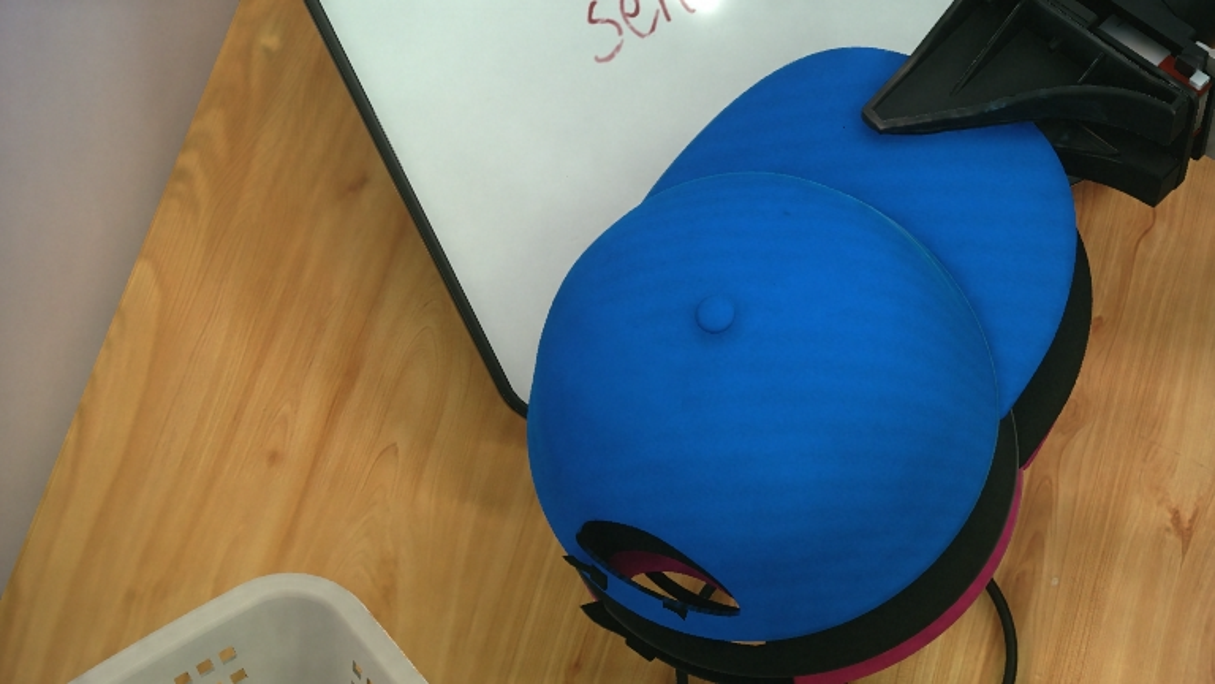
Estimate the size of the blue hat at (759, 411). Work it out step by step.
True size ≈ 21.3 cm
Edge pixels: (654, 622), (898, 134)
Size in the image = √((898 - 654)² + (622 - 134)²) = 546 px
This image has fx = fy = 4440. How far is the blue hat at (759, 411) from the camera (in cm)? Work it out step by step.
Distance = focal length × true size / size in the image = 4440 × 21.3 / 546 = 173.2 cm
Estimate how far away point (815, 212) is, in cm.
164.2
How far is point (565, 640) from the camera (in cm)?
191.9
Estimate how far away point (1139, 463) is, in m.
1.929
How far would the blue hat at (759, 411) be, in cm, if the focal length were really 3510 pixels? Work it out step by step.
Distance = focal length × true size / size in the image = 3510 × 21.3 / 546 = 136.9 cm
